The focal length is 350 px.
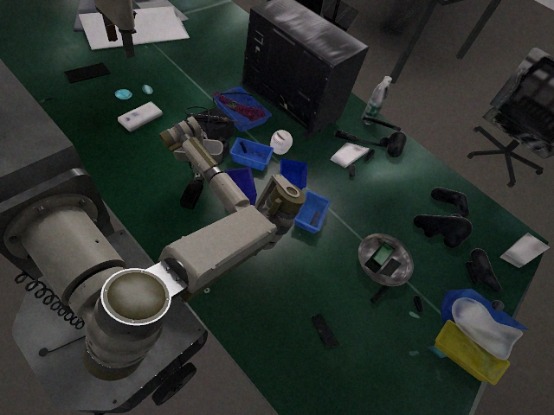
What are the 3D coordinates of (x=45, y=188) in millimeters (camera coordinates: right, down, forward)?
(-323, -27, 483)

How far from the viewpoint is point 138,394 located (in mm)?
1340

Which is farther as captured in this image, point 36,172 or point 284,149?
point 284,149

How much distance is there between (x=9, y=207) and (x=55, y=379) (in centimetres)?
97.3

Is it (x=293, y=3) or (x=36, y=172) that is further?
(x=293, y=3)

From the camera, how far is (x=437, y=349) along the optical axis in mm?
1026

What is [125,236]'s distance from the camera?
1.460m

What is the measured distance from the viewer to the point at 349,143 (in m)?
1.429

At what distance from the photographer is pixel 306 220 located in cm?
120.8

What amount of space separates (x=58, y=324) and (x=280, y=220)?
1.046 metres

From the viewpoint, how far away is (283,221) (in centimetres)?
68.7

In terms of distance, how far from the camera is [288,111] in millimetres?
1414

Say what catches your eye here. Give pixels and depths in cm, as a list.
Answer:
- water bottle (377, 96): 141.4 cm
- blue bin (496, 316): 107.4 cm
- black lumpy mass (458, 230): 121.8 cm
- stainless steel bowl (405, 258): 116.9 cm
- black computer tower (311, 65): 119.8 cm

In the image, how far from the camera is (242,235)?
0.575 meters

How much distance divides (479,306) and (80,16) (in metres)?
2.025

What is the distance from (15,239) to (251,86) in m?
1.190

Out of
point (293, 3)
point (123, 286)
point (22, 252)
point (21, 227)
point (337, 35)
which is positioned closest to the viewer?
point (123, 286)

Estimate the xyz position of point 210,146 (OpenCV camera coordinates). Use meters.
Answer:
(-0.201, -0.185, 1.049)
